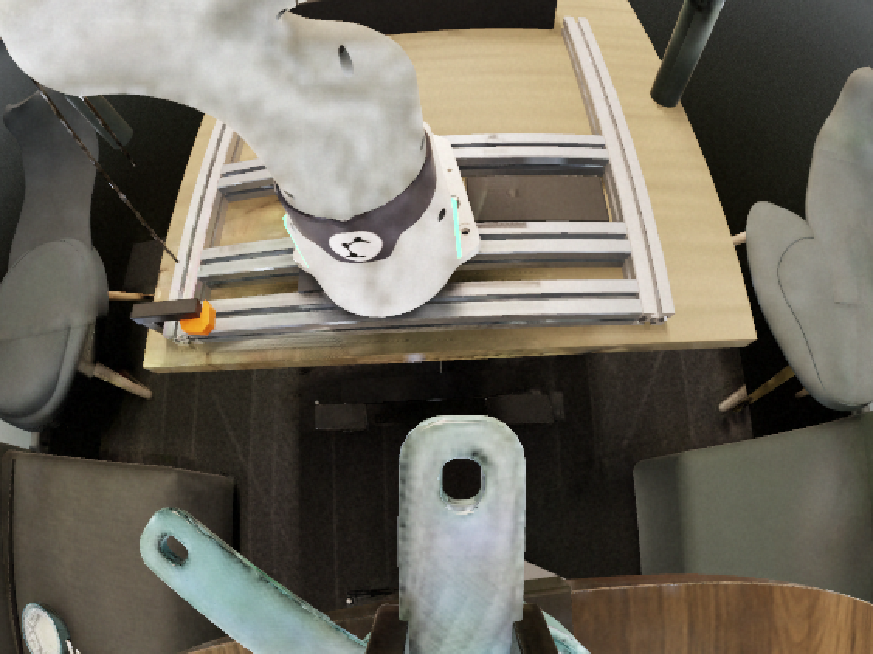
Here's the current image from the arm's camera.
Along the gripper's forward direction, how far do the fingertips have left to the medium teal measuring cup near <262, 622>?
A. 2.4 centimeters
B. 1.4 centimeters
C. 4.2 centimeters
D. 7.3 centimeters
A.
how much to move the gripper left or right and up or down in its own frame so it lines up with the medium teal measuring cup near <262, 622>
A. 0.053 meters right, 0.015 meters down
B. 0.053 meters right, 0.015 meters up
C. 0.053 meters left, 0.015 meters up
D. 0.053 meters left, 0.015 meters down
D.
